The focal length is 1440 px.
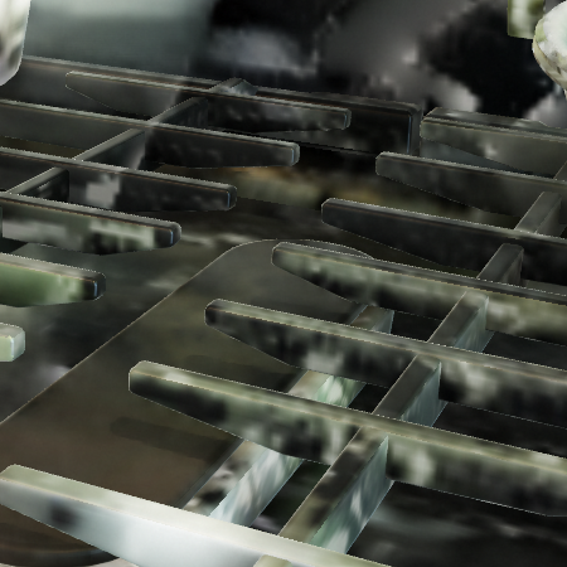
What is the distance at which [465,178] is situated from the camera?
0.50 meters

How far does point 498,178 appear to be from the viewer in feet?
1.62

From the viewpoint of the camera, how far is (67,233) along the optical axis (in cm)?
44.1

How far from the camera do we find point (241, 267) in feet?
1.56

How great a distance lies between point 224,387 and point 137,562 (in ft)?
0.20

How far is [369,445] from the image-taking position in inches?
12.29

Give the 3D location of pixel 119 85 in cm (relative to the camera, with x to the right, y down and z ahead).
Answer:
(-6.9, -8.3, 59.8)

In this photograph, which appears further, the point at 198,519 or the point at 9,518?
the point at 9,518

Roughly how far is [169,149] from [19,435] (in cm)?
19.8

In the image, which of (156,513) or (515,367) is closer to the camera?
(156,513)

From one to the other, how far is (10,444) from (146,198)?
0.468 feet

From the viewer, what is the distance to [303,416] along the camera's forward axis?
32.5 centimetres

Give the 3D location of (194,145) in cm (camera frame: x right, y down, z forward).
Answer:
(-3.3, -5.1, 52.9)

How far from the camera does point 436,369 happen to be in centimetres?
35.3

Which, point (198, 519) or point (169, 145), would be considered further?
point (169, 145)

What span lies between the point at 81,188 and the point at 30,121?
3.13 inches

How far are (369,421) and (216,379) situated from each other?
0.04 m

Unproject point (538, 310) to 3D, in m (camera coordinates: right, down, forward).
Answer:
(0.069, 0.007, 0.395)

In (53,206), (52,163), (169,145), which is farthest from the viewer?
(169,145)

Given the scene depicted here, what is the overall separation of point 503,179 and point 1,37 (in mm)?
203

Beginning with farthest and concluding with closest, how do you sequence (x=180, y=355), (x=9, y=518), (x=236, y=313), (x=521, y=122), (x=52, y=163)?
1. (x=521, y=122)
2. (x=52, y=163)
3. (x=180, y=355)
4. (x=236, y=313)
5. (x=9, y=518)

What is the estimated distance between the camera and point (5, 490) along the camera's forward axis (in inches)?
11.34

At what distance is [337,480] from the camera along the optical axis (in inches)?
11.69
